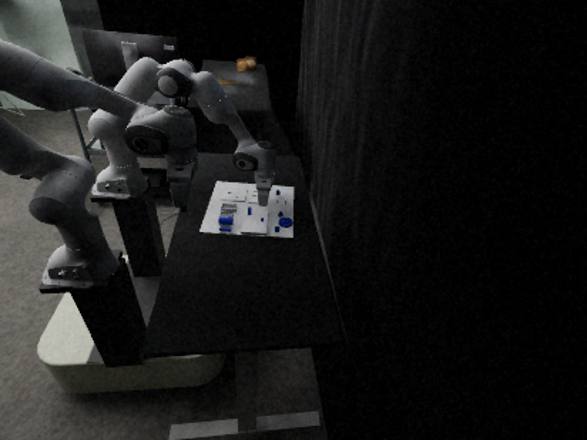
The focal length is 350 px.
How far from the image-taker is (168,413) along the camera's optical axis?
5.428 ft

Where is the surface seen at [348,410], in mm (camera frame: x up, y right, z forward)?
(-933, 269, 1700)

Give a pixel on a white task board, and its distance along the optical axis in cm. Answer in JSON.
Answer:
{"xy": [227, 198], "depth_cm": 161.6}

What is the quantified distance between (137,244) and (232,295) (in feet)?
2.578

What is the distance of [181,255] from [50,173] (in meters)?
0.501

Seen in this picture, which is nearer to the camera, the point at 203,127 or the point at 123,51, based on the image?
the point at 123,51

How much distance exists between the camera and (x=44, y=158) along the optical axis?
96.4 cm

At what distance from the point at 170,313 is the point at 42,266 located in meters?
1.651

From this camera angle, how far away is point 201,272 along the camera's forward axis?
1.278m

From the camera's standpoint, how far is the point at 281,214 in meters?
1.545

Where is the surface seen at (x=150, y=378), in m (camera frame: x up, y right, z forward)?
(-0.722, -0.654, 1.629)

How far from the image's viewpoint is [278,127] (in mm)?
2672

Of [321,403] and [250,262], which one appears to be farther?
[321,403]

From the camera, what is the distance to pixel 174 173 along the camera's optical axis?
957 millimetres

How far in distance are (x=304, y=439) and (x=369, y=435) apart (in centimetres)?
30.8

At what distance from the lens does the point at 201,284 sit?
4.060 feet

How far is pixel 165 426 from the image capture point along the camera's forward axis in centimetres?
161.2

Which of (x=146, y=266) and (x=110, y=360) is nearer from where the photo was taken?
(x=110, y=360)
